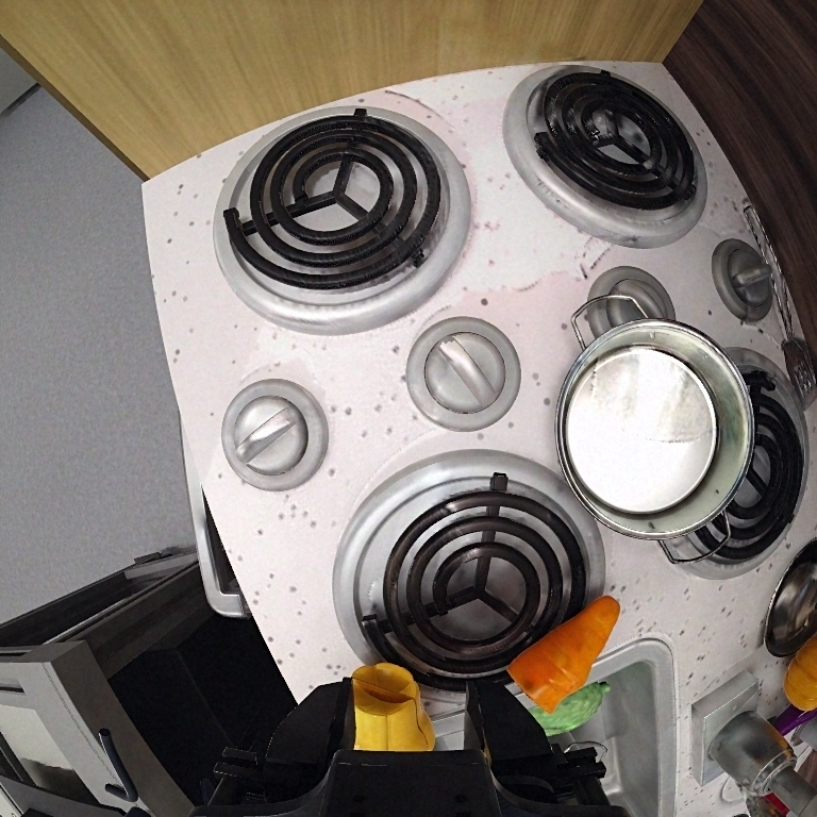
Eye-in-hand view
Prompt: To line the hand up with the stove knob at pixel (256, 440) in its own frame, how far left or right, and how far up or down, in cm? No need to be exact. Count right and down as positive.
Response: [-7, -9]

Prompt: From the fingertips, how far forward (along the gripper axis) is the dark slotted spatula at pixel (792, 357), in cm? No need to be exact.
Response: 7

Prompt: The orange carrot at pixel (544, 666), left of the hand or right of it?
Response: right

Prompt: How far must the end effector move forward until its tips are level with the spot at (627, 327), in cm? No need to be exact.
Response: 4

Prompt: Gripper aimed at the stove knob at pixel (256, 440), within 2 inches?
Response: No.

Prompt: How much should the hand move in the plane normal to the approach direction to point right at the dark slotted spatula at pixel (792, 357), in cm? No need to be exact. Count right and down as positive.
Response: [25, -14]

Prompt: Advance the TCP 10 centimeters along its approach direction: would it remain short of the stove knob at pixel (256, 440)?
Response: No.

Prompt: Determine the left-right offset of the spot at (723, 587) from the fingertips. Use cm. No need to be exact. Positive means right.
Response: 20

